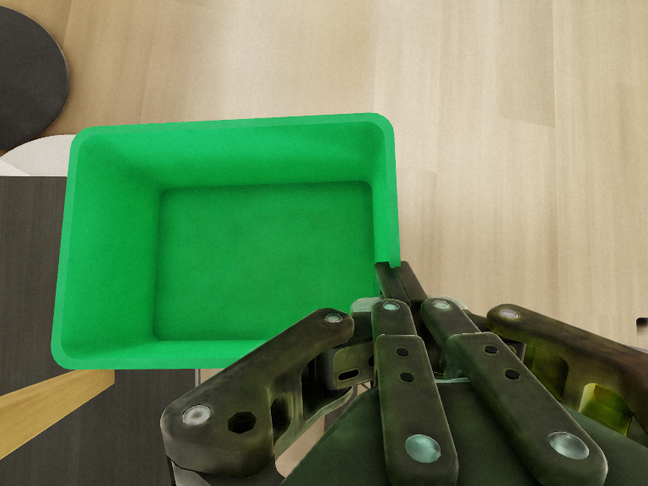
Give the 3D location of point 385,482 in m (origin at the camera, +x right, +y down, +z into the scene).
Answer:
(0.011, 0.041, 0.069)

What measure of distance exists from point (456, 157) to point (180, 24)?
2.499ft

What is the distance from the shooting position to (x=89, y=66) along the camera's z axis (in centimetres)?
89.6

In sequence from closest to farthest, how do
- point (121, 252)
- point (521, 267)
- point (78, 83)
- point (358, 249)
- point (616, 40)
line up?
point (121, 252) → point (358, 249) → point (78, 83) → point (521, 267) → point (616, 40)

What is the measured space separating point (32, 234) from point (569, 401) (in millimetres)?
525

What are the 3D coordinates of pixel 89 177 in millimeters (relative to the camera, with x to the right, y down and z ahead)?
(-107, -30, 182)

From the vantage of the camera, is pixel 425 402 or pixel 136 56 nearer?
pixel 425 402

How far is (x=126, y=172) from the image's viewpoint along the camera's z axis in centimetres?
21.0

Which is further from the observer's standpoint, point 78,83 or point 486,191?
point 486,191

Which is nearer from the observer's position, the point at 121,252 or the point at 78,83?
the point at 121,252

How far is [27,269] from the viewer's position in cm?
44.3

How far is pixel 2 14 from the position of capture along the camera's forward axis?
33.34 inches

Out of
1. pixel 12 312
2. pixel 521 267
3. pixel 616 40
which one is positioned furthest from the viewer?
pixel 616 40

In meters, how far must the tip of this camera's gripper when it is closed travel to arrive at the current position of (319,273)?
0.069

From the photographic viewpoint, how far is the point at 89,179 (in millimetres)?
183

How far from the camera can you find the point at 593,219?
3.688ft

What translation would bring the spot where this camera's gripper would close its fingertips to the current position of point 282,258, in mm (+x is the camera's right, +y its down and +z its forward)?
(-52, -8, 64)

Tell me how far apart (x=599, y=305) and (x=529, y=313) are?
3.932ft

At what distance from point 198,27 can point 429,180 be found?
682 millimetres

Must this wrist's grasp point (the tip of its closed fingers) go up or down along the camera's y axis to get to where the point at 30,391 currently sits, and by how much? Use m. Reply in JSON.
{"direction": "down", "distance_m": 0.090}

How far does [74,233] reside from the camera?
17.2cm

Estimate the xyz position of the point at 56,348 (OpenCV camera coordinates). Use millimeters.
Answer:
(-108, 43, 162)

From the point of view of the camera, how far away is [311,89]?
1001 millimetres

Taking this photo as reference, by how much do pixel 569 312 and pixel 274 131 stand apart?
1.141m

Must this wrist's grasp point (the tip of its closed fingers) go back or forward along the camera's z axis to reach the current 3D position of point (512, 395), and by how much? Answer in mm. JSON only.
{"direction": "back", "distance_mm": 90}

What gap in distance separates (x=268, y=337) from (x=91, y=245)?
0.102 metres

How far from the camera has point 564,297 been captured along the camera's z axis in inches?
42.03
